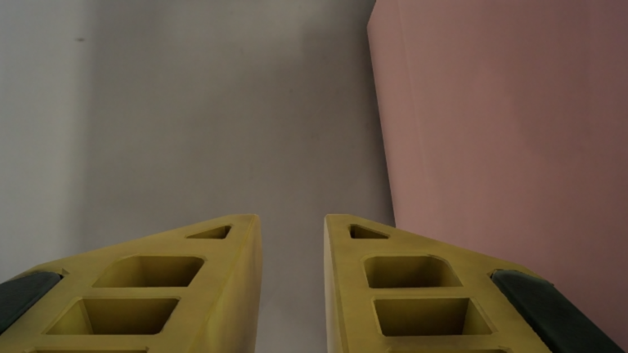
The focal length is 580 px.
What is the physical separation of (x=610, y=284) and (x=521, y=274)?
2.6cm

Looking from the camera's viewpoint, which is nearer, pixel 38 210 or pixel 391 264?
pixel 391 264

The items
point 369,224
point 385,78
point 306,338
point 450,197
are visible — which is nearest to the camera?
point 369,224

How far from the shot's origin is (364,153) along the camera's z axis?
219 mm

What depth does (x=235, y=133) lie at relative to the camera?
0.217 meters

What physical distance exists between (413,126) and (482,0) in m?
0.061

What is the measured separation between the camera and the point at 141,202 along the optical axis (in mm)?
204

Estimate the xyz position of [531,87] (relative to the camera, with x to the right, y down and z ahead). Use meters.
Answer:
(0.040, -0.016, 0.106)

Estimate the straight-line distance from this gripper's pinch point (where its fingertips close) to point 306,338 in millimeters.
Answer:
100

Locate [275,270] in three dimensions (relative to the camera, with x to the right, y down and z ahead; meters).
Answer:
(-0.013, 0.032, 0.199)

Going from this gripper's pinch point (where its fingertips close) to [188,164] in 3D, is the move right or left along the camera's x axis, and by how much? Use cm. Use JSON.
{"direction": "left", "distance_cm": 4.2}

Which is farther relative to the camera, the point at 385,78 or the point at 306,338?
the point at 385,78

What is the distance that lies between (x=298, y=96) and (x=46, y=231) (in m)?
0.103

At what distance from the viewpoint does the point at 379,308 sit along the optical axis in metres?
0.065

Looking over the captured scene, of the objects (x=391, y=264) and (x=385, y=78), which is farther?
(x=385, y=78)

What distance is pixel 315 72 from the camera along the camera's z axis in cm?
23.0

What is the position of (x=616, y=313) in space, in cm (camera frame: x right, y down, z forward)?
(4.4, 2.0, 8.4)

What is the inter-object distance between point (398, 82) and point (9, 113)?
142mm

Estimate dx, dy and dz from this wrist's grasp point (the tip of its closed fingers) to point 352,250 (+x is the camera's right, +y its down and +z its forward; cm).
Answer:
(0.9, 0.0, -2.4)

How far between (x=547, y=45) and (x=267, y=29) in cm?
15.3

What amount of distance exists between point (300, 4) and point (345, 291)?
19.6cm

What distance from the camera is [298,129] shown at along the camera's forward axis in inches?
8.66

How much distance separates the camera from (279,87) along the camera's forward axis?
226 mm

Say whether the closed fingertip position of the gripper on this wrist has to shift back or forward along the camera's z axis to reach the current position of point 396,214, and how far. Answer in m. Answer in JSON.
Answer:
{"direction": "forward", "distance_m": 0.104}

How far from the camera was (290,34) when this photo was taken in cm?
23.5

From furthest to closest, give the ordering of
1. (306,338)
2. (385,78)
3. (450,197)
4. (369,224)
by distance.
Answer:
(385,78) > (306,338) > (450,197) > (369,224)

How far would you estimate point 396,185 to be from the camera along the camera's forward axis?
203 millimetres
